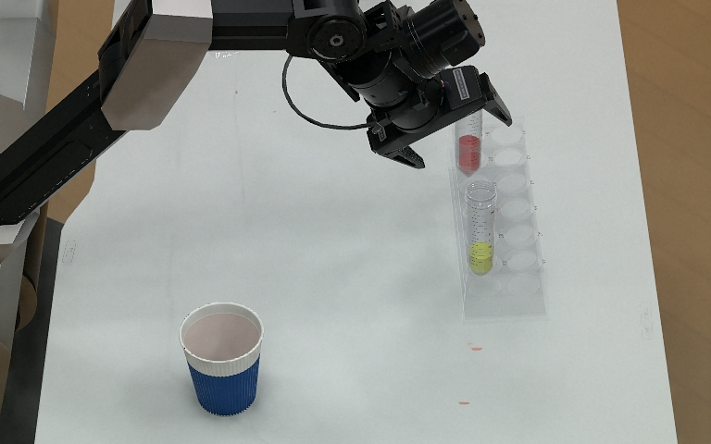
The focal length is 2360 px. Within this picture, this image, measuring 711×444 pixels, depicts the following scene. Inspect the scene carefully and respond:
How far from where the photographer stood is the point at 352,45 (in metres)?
2.098

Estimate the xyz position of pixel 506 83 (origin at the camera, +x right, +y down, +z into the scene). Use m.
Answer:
(0.162, -0.148, 2.528)

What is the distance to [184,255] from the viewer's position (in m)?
2.345

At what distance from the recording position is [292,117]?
8.190ft

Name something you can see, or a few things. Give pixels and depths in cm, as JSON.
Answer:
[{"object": "test tube", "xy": [479, 209], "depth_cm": 222.3}]

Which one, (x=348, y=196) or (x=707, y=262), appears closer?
(x=348, y=196)

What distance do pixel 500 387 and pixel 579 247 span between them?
20.6 centimetres

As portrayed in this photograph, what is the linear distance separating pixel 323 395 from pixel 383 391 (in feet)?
0.184

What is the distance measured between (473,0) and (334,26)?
1.904ft

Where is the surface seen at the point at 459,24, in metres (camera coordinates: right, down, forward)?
(0.093, -0.177, 2.112)

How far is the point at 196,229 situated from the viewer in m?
2.372

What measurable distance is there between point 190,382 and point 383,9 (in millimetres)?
397

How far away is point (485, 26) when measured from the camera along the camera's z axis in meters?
2.601

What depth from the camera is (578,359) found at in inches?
87.76

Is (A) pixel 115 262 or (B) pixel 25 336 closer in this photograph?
(A) pixel 115 262

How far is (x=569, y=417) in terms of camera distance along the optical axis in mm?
2175

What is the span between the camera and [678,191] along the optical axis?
11.170ft

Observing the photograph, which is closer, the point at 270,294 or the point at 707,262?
the point at 270,294
